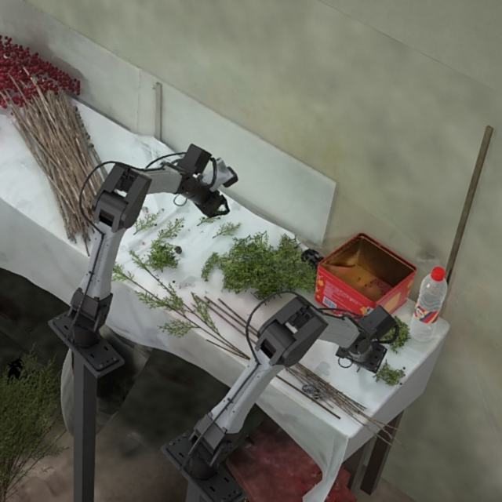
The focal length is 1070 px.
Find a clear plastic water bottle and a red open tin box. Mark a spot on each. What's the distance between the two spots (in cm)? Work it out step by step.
Clear plastic water bottle: at (419, 319), depth ~ 271.5 cm
Red open tin box: at (354, 260), depth ~ 290.8 cm
Difference across the image ~ 20.9 cm
Depth difference = 290.8 - 271.5 = 19.3 cm
Straight-line distance = sqrt(difference across the image**2 + depth difference**2) = sqrt(20.9**2 + 19.3**2) = 28.4 cm
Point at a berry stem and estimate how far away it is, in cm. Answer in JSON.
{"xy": [14, 78], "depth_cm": 323.2}
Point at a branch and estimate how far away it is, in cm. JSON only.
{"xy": [170, 300], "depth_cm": 273.5}
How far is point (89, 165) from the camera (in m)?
3.059
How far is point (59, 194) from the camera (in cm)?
294.8
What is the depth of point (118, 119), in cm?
326.6
